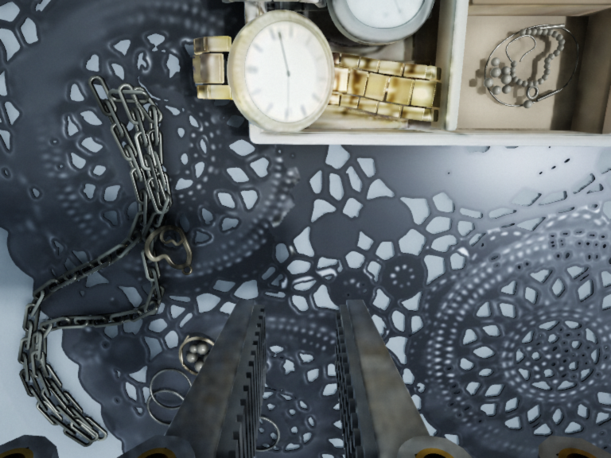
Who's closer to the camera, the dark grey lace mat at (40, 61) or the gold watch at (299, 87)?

gold watch

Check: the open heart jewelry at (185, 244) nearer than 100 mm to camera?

Nope

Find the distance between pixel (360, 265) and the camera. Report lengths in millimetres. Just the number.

181

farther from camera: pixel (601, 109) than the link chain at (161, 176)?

Nope

